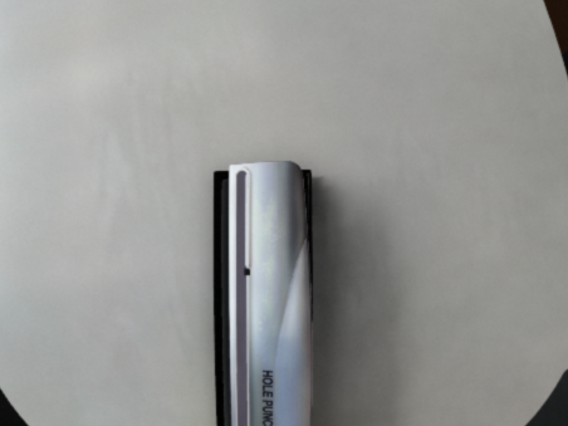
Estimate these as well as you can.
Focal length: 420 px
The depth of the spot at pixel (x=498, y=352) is 0.241 meters.
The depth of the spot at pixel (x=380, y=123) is 0.256 meters.
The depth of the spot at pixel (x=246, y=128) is 0.256 meters.
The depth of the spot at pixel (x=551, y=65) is 0.260 meters.
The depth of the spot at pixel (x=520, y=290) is 0.244 meters.
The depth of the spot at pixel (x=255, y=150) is 0.255 meters.
